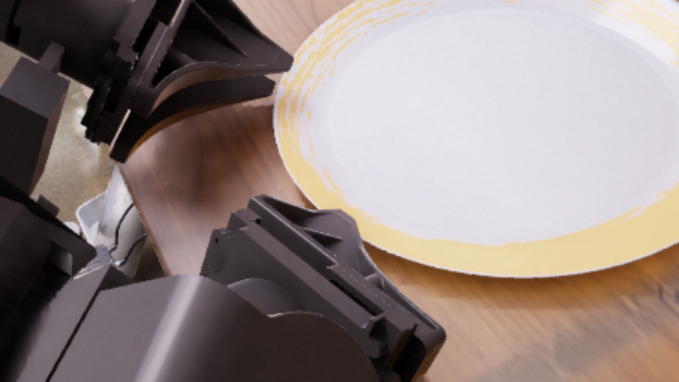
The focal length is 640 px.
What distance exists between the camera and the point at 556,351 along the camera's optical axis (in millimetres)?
324

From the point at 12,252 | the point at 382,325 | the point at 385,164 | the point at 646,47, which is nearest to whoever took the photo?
the point at 12,252

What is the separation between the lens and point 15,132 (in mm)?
287

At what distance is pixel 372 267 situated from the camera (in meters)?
0.28

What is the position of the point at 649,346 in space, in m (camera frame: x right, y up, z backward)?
(0.137, -0.073, -0.325)

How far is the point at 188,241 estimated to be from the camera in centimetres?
37.5

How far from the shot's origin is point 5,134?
0.29 m

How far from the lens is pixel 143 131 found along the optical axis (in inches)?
14.61

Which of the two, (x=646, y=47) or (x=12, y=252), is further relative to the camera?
(x=646, y=47)

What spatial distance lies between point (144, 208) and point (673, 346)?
287 mm

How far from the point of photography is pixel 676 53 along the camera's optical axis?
43.8cm

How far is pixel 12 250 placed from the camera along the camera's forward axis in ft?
0.52

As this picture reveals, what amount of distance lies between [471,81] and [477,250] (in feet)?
0.45

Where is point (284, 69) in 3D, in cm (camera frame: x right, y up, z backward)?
(-3.8, 7.5, -41.1)

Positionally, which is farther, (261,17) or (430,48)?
(261,17)

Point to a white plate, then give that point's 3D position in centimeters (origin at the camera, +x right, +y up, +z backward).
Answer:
[534, 122], at (11.0, 3.9, -41.8)

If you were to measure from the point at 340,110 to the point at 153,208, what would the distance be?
0.456 feet

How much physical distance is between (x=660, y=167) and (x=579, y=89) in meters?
0.07
